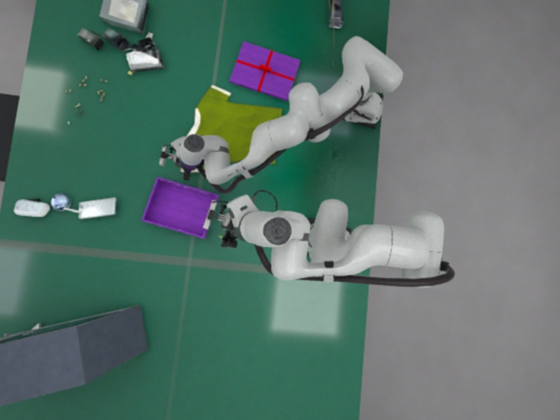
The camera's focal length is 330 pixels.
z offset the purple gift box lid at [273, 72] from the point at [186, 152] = 0.4 m
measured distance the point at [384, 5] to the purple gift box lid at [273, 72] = 0.7 m
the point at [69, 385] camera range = 1.1 m
